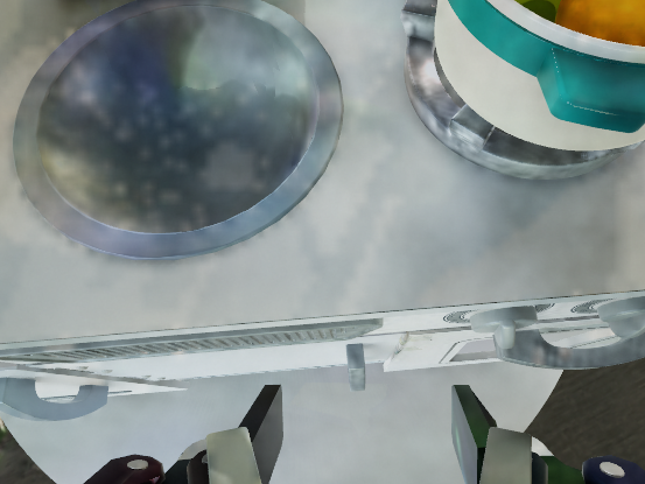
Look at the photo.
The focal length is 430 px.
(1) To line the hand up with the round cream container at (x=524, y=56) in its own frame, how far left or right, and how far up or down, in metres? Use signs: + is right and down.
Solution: (+0.052, -0.120)
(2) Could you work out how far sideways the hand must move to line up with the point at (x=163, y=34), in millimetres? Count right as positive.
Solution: -119
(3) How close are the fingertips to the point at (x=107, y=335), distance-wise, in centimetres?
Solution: 11.5
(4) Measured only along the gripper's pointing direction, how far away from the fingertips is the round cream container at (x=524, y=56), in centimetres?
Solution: 0.6
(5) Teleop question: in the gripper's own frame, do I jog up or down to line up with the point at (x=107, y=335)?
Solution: up
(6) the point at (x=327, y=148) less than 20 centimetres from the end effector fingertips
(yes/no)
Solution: yes
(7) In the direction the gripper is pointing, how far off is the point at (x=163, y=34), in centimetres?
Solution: 13.0
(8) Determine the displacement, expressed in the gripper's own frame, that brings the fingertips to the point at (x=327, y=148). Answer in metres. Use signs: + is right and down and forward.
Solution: (-0.018, -0.096, +0.075)
